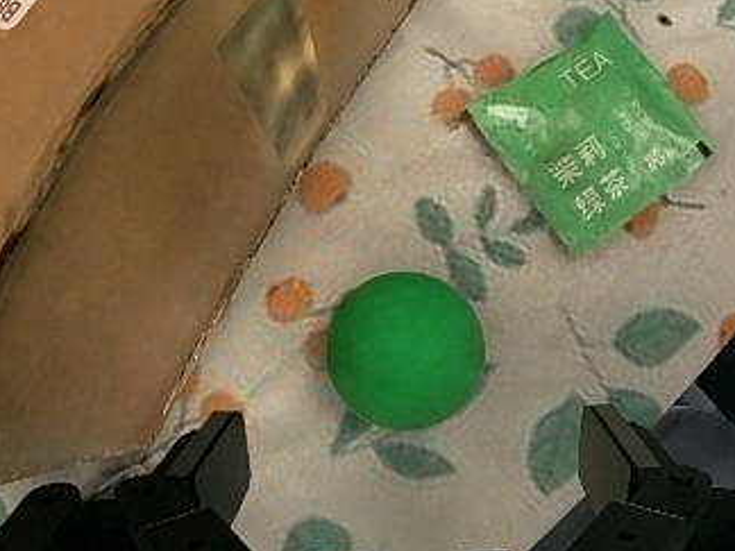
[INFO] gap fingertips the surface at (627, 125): 7.7 in
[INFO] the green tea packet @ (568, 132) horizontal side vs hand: Right
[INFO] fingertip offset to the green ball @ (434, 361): 0.3 in to the right / 0.1 in up / 2.2 in forward
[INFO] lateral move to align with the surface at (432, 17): 0.4 in to the right
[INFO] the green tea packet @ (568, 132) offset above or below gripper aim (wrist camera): 3.4 in up
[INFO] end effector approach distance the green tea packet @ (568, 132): 5.4 in
